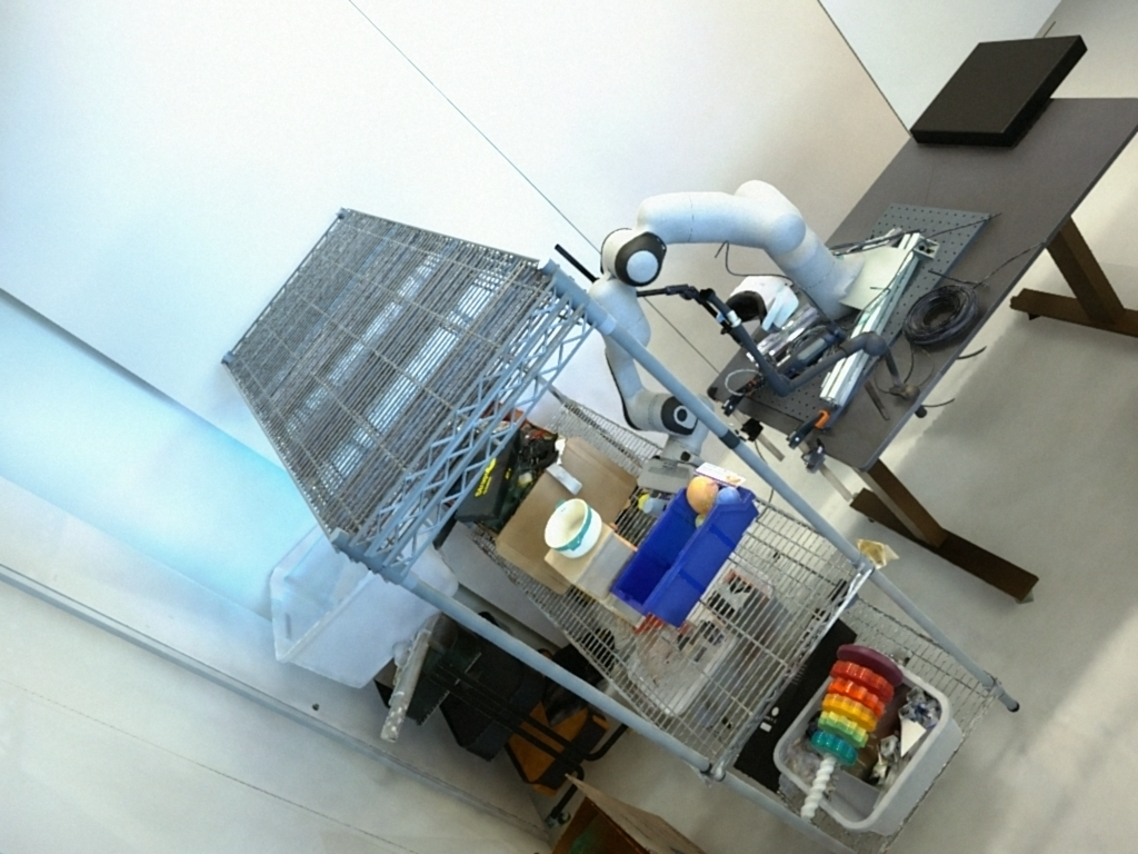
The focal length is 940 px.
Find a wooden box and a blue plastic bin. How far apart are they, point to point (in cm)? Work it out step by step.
Wooden box: pixel (599, 578), depth ≈ 210.3 cm
Blue plastic bin: pixel (665, 592), depth ≈ 201.6 cm
Offset across the image ≈ 13.8 cm
Depth offset = 210.3 - 201.6 = 8.7 cm
Straight-line distance = sqrt(offset across the image^2 + depth offset^2) = sqrt(13.8^2 + 8.7^2) = 16.3 cm
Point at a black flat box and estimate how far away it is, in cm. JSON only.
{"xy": [1009, 73], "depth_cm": 226.3}
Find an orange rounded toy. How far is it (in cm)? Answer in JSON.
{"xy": [707, 488], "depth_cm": 207.7}
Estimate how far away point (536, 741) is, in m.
2.765
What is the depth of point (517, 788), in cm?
311.6
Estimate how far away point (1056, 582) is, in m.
2.312
